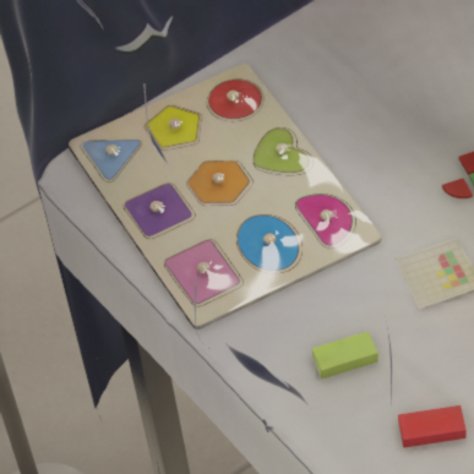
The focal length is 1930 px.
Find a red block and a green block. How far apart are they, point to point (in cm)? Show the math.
Red block: pixel (423, 432), depth: about 178.9 cm
Green block: pixel (346, 348), depth: about 185.1 cm
Gap in the image plane: about 10.5 cm
Depth gap = 185.1 - 178.9 = 6.2 cm
Distance = sqrt(gap in the image plane^2 + depth gap^2) = sqrt(10.5^2 + 6.2^2) = 12.2 cm
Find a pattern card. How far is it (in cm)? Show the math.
Location: (442, 260)
Opposite edges: (406, 283), (468, 261)
Span in the image = sqrt((468 - 406)^2 + (283 - 261)^2) = 66 px
True span: about 6.7 cm
Depth = focal length * true span / span in the image = 1930 * 6.7 / 66 = 195.9 cm
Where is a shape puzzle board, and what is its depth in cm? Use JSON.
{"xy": [230, 175], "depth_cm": 199.5}
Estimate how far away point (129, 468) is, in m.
2.665
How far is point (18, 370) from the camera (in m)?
2.774
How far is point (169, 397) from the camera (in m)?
2.322
